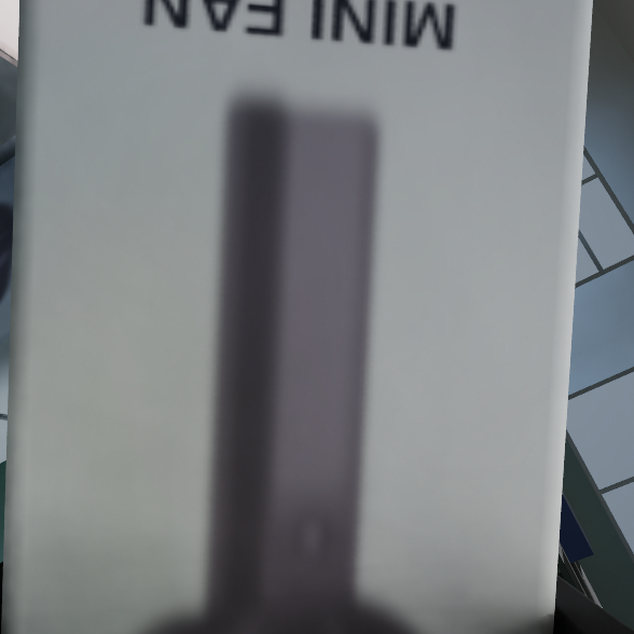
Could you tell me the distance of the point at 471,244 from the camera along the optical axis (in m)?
0.077

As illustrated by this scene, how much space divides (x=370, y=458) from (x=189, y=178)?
0.136 ft

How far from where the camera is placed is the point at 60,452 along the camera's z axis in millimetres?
74

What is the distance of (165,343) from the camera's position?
0.074 metres

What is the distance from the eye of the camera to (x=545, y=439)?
78 mm

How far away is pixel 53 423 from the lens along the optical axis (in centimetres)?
7.4

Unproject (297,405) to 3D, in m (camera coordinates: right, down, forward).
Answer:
(-0.002, 0.011, 0.076)

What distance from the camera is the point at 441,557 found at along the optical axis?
3.07 inches

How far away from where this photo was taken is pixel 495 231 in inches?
3.02

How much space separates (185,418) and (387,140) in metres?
0.043

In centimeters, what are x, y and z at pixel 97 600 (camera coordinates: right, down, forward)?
(-2.7, 3.5, 7.5)

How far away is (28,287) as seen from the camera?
2.86 inches

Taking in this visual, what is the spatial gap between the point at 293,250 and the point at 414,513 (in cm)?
3.7

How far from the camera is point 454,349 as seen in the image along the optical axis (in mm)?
77

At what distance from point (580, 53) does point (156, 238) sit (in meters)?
0.058

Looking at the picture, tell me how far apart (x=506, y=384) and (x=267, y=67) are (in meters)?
0.050

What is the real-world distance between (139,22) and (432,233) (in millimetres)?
44

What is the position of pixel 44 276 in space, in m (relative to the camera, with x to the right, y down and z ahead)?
(-0.033, -0.005, 0.073)
